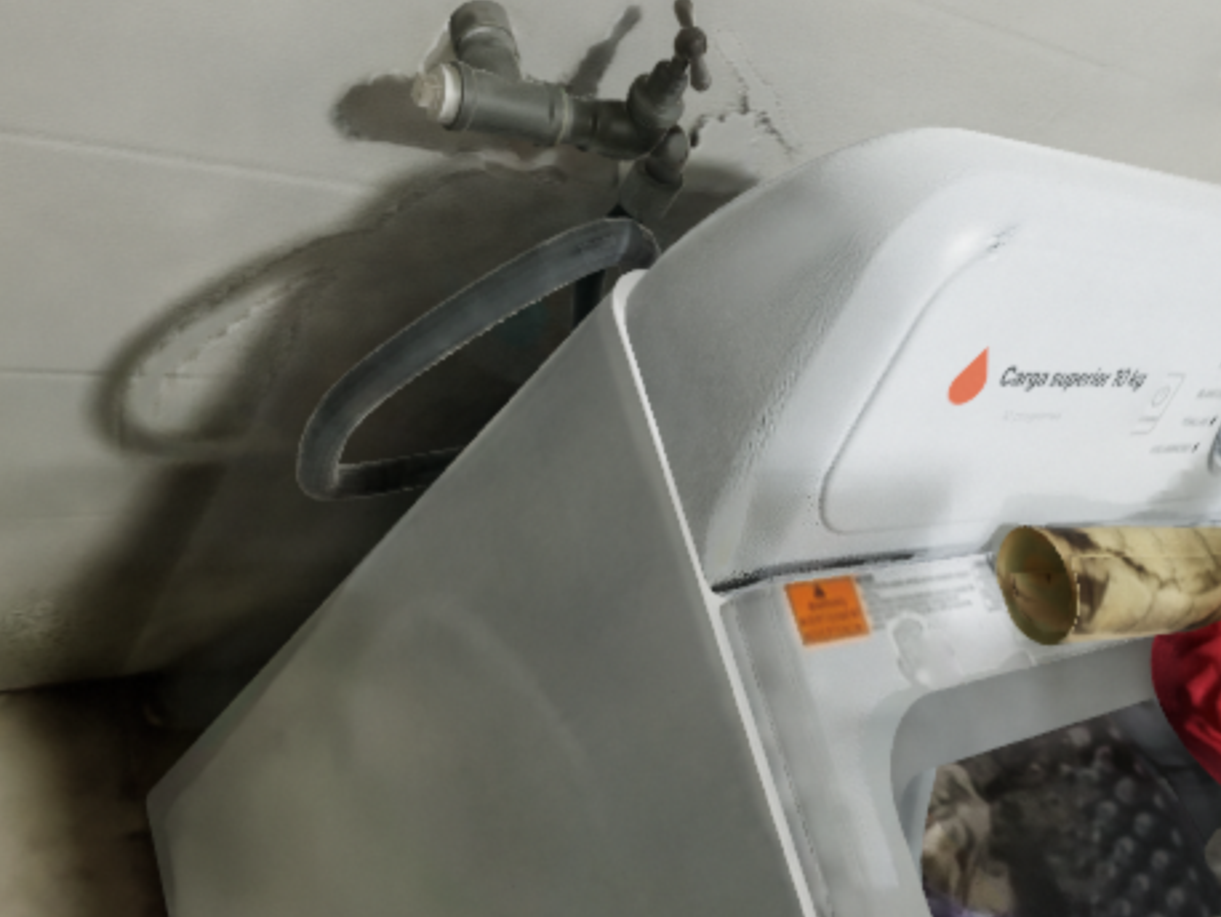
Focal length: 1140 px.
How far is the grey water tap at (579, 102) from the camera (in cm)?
52.2
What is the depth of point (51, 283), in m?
0.598
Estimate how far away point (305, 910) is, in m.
0.785
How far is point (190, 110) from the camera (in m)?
0.519
